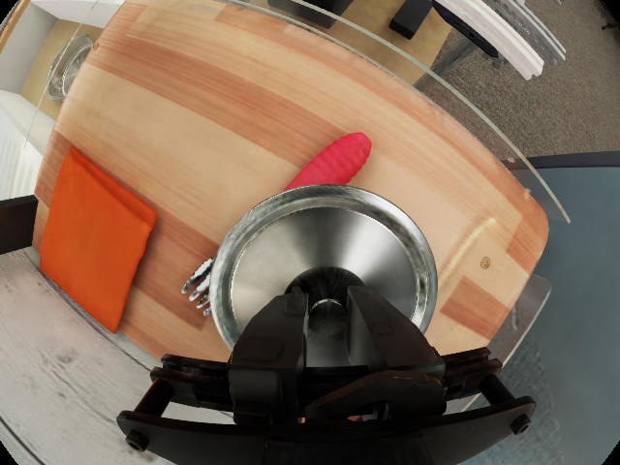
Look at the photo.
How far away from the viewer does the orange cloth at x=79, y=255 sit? 13.1 centimetres
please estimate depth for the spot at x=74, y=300 13.6 centimetres
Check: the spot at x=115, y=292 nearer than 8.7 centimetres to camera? nope
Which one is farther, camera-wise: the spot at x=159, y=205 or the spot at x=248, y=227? the spot at x=159, y=205
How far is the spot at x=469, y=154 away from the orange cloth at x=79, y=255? 26.9 centimetres
